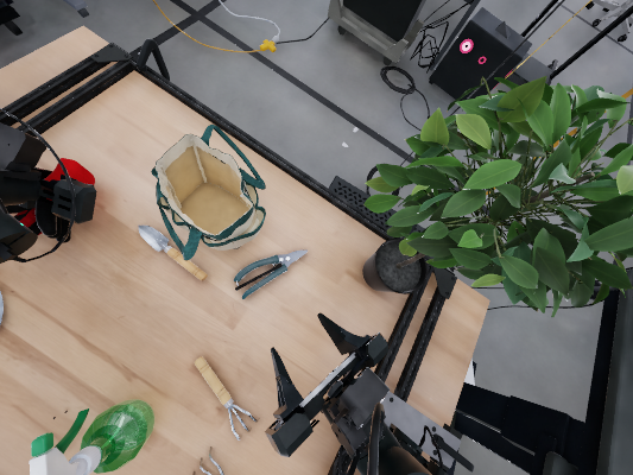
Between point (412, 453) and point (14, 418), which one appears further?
point (14, 418)

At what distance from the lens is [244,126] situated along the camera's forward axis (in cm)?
164.9

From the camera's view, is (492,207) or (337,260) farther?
(337,260)

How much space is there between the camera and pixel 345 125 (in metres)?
1.833

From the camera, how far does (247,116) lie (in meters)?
1.678

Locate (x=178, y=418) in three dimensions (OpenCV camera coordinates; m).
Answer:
(-0.233, 0.307, 0.409)

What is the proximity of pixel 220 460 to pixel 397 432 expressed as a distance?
11.68 inches

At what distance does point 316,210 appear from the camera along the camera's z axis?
579 mm

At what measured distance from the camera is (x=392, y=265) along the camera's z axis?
0.480 m

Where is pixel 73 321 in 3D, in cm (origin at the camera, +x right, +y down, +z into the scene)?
(-42.4, 14.5, 41.9)

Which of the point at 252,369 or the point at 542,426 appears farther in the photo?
the point at 542,426

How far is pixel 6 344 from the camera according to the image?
392 millimetres

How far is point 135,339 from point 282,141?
1508mm

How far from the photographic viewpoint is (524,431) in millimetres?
523

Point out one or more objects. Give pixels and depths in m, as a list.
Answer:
- hand rake [217, 388]: 0.414 m
- green spray bottle [112, 442]: 0.325 m
- green plant [536, 276]: 0.170 m
- pruning shears [279, 270]: 0.505 m

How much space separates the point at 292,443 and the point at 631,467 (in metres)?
0.574

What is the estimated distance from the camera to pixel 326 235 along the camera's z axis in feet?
1.851

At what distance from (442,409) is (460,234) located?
1.563ft
